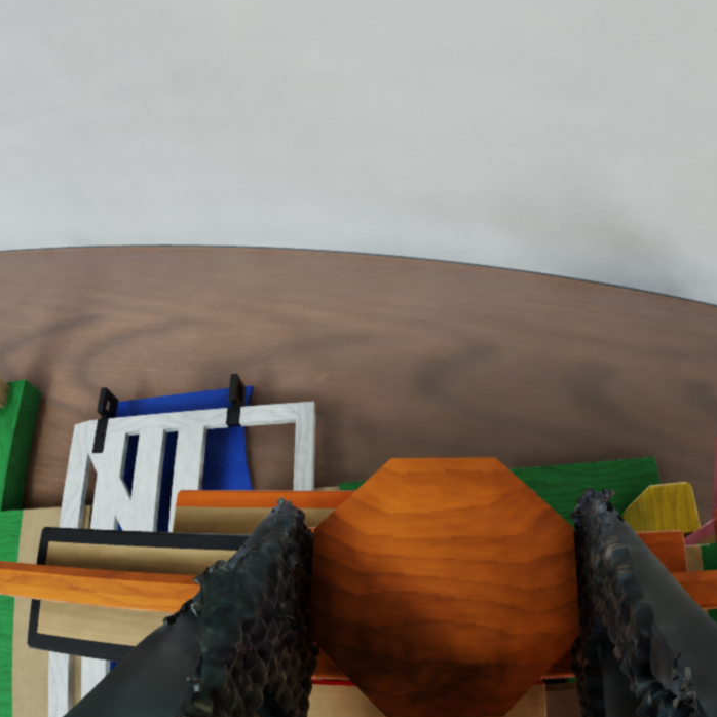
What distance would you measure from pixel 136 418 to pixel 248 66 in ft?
0.672

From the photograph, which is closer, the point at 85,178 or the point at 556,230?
the point at 556,230

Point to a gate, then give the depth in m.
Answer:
(105,450), 0.320 m

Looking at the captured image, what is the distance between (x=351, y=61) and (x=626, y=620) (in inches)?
11.12

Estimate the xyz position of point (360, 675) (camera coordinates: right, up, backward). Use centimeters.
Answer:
(-0.1, -4.8, -8.1)

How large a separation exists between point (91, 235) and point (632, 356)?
41.2 centimetres

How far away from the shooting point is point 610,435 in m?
0.313

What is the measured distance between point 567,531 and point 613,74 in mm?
241

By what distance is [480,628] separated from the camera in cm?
7.7

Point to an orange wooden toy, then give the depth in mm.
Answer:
(491, 579), 81 mm

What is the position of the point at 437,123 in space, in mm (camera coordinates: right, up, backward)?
(38, 127, -297)

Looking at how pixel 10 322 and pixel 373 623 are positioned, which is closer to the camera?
pixel 373 623

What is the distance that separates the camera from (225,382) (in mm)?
364

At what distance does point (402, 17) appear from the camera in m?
0.246

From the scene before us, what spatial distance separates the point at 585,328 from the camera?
35.2 centimetres

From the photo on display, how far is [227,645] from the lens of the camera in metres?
0.058

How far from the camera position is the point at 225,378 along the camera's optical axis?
0.366m

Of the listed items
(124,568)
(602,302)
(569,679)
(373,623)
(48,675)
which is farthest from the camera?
(602,302)

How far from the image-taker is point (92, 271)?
0.438 meters
